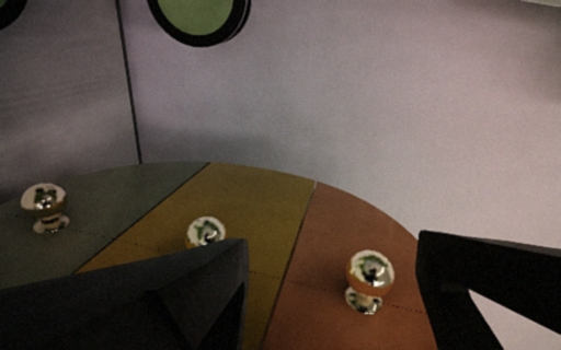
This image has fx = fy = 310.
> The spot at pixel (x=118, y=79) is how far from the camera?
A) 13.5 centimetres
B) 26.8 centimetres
B
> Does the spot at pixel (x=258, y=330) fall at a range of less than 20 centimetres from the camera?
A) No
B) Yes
B
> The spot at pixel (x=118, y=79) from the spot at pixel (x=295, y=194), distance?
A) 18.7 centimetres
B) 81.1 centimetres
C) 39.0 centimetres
A
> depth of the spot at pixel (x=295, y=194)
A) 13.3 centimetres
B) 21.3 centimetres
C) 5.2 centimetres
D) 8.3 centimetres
B
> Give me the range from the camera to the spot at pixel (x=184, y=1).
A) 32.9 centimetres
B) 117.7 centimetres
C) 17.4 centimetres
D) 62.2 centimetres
C
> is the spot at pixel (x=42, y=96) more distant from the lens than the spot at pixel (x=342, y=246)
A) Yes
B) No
A
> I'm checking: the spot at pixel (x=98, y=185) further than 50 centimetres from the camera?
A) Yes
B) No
B
